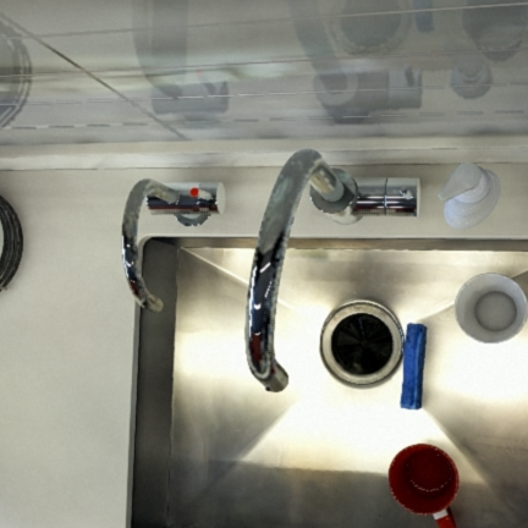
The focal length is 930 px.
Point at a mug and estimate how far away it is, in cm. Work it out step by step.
Pixel: (418, 479)
Edges: (421, 514), (425, 443)
Apparent size = √((425 − 421)² + (514 − 443)²) = 71 px
Real size ≈ 8.8 cm
Distance = focal length × real size / apparent size = 930 × 8.8 / 71 = 115.3 cm
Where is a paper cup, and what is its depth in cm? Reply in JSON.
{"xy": [478, 302], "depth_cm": 127.0}
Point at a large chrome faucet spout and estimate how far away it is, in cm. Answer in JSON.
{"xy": [311, 169], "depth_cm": 85.8}
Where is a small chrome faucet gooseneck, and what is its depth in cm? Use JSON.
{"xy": [132, 231], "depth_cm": 100.7}
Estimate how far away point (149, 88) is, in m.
0.89
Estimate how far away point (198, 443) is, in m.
1.38
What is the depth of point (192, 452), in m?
1.38
